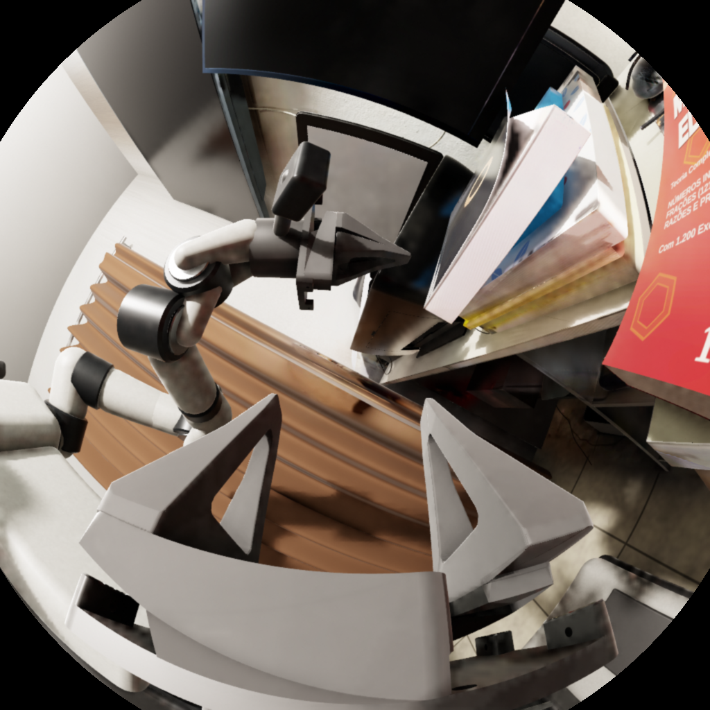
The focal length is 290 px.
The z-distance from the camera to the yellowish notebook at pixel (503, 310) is 221 mm.
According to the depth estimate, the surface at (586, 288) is 143 mm from the camera.
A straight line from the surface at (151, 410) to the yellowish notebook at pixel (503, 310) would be 508 mm long.
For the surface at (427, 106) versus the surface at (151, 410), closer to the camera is the surface at (427, 106).
